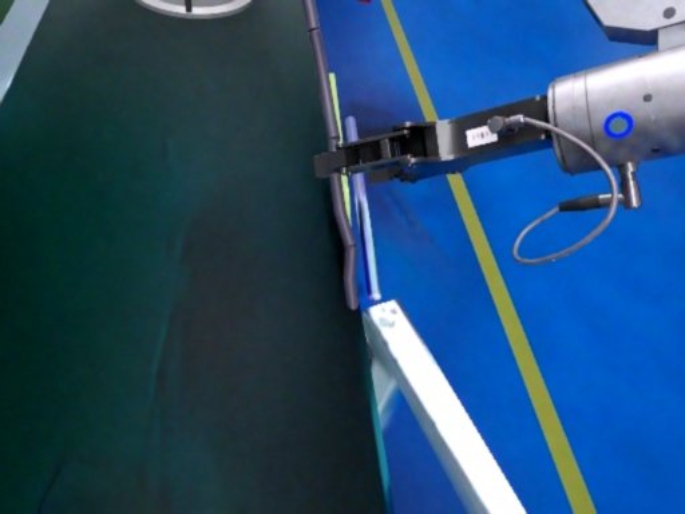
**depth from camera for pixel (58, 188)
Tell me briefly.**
Somewhere near 43.6 cm.

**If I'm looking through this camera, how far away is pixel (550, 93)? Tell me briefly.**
That's 28.7 cm.

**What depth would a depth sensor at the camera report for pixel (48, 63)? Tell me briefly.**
Estimated at 54.4 cm.

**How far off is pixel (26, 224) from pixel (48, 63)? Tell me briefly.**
They're about 23.2 cm apart.

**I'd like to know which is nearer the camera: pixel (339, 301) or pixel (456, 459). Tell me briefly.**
Pixel (456, 459), by the look of it.

